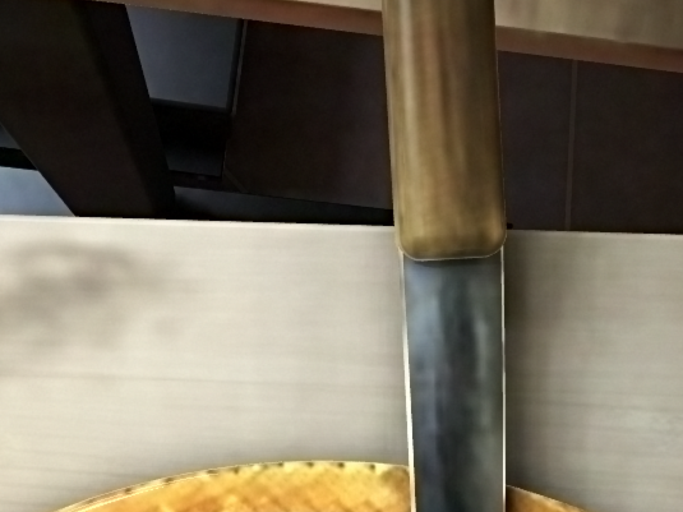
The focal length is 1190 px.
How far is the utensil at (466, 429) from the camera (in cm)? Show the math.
Physical size ≈ 1.8 cm
Edges: (407, 432), (505, 428)
Size in the image = sqrt((505 - 407)^2 + (432 - 428)^2) = 98 px
Distance from the camera = focal length * physical size / size in the image = 1190 * 1.8 / 98 = 21.9 cm
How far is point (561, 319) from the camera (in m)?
0.24
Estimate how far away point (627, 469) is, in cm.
23.9
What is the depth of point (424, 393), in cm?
21.2
